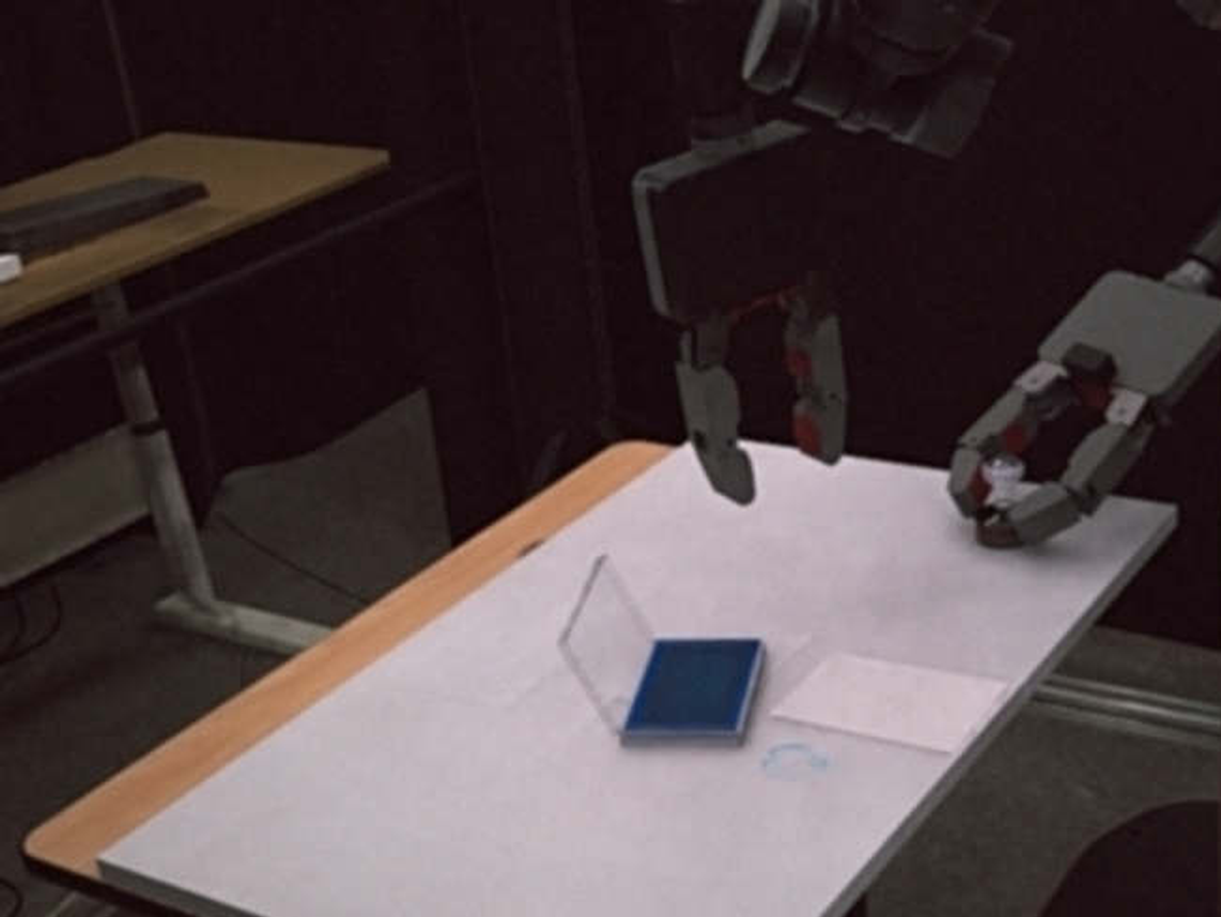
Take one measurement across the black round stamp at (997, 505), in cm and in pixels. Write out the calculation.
Actual size ≈ 6.9 cm
Endpoints: (995, 539), (1000, 456)
Apparent size = √((1000 − 995)² + (539 − 456)²) = 83 px
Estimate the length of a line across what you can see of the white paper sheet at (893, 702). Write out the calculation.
Actual size ≈ 14.5 cm
Endpoints: (797, 685), (980, 718)
Apparent size = √((980 − 797)² + (718 − 685)²) = 186 px
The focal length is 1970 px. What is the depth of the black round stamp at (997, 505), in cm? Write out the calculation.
Distance = focal length × actual size / apparent size = 1970 × 6.9 / 83 = 163.8 cm
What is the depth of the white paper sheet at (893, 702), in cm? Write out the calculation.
Distance = focal length × actual size / apparent size = 1970 × 14.5 / 186 = 153.6 cm
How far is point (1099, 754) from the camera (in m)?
2.47
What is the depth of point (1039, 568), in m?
1.63
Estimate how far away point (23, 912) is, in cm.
236.6
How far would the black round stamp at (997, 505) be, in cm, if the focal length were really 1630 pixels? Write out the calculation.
Distance = focal length × actual size / apparent size = 1630 × 6.9 / 83 = 135.5 cm
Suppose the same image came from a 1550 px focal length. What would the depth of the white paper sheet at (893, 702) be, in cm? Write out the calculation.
Distance = focal length × actual size / apparent size = 1550 × 14.5 / 186 = 120.8 cm
